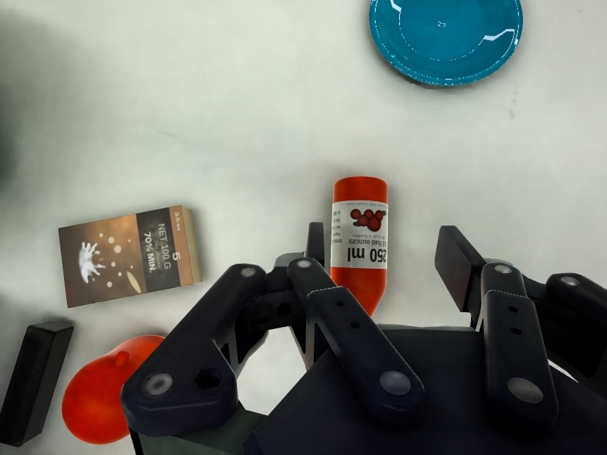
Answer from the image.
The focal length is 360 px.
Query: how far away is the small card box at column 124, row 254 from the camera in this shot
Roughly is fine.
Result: approximately 21 cm
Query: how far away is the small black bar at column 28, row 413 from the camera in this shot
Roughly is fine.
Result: approximately 20 cm
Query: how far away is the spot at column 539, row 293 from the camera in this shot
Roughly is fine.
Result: approximately 12 cm
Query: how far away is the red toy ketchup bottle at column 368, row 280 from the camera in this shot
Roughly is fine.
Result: approximately 20 cm
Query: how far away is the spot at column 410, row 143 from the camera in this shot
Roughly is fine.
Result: approximately 24 cm
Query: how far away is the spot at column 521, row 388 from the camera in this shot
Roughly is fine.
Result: approximately 7 cm
